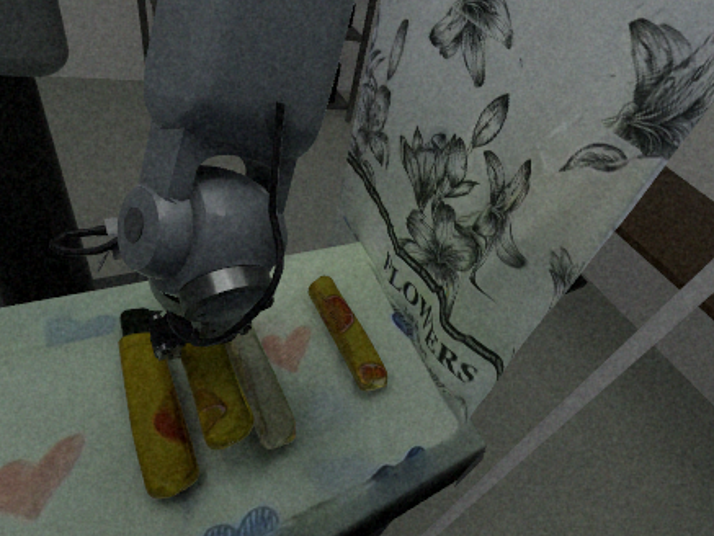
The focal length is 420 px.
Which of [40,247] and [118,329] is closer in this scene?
[118,329]

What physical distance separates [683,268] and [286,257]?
1.138m

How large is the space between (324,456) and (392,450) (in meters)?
0.095

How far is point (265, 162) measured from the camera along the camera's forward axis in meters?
0.315

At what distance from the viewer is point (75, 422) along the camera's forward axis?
1.928 feet

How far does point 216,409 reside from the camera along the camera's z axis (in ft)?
1.649

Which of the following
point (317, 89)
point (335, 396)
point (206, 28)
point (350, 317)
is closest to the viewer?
point (206, 28)

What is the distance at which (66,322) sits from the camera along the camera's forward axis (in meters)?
0.675

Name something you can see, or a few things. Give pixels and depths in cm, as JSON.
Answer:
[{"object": "yellow sleeve", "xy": [216, 391], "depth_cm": 51.6}]

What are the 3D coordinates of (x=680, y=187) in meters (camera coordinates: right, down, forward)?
(1.358, -0.339, 1.525)

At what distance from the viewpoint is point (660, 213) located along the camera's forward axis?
1.320 meters

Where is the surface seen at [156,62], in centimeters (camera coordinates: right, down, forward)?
(-11.3, -12.3, 27.8)

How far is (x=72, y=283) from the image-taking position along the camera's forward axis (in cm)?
87.6

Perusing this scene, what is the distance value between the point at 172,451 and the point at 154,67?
1.389 feet

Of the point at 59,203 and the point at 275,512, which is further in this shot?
the point at 59,203

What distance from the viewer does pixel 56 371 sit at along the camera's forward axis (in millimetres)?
626

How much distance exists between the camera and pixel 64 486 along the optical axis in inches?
21.31

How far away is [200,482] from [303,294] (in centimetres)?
31.4
